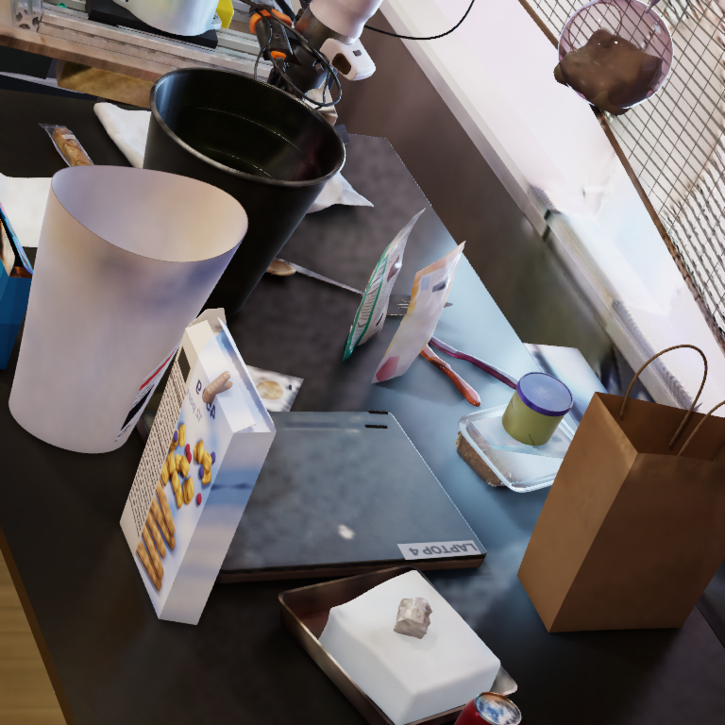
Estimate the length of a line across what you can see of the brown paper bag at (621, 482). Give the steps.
Real size ≈ 30.4 cm
Opposite edges: (621, 396), (621, 629)
Size in pixels = 629 − 396 = 233 px
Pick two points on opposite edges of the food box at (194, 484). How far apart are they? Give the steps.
Real size ≈ 31.4 cm
Opposite edges: (153, 606), (239, 354)
Size in pixels = √((239 − 153)² + (606 − 354)²) = 266 px
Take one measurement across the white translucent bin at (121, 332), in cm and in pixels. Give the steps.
Real size ≈ 35.4 cm
Opposite edges: (99, 453), (156, 171)
Size in pixels = √((156 − 99)² + (453 − 171)²) = 288 px
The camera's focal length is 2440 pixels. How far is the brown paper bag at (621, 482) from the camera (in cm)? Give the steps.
Depth = focal length × real size / size in pixels = 2440 × 30.4 / 233 = 318.4 cm
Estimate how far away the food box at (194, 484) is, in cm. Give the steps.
Depth = focal length × real size / size in pixels = 2440 × 31.4 / 266 = 288.0 cm
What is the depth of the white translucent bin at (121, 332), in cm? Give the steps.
Depth = focal length × real size / size in pixels = 2440 × 35.4 / 288 = 299.9 cm
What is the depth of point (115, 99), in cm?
394.7
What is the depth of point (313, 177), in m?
3.358
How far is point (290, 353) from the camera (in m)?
3.373
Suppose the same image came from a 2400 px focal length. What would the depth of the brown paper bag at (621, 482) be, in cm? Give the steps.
Depth = focal length × real size / size in pixels = 2400 × 30.4 / 233 = 313.1 cm
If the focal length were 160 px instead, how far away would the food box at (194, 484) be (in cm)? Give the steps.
Depth = focal length × real size / size in pixels = 160 × 31.4 / 266 = 18.9 cm
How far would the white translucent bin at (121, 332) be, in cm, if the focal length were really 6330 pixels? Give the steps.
Depth = focal length × real size / size in pixels = 6330 × 35.4 / 288 = 778.1 cm
